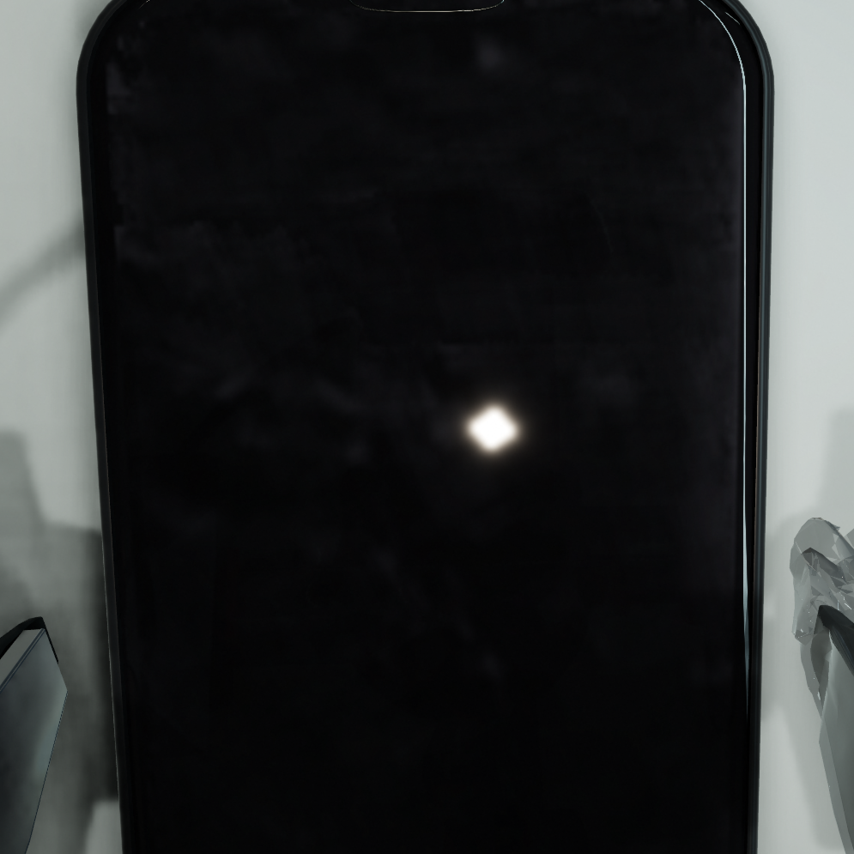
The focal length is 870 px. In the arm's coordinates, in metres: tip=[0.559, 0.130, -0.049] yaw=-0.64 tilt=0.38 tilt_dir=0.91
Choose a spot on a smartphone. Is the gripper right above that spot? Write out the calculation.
Smartphone: pixel (398, 490)
Going straight down, the gripper lands at: (435, 642)
Error right in the picture: about -0.004 m
Error up in the picture: about 0.018 m
Picture right, in the arm's axes = (cos(yaw), sin(yaw)) = (cos(-0.64), sin(-0.64)) = (0.802, -0.597)
Picture up, in the arm's axes = (-sin(yaw), cos(yaw)) = (0.597, 0.802)
Move = error right * picture right + error up * picture up = -0.004 * (0.802, -0.597) + 0.018 * (0.597, 0.802) = (0.008, 0.017) m
Target = tip + move = (0.559, 0.130) + (0.008, 0.017) = (0.567, 0.147) m
Distance to move = sqrt(0.008^2 + 0.017^2) = 0.019 m
Lined up (within 0.02 m)? 0.019 < 0.02, so yes
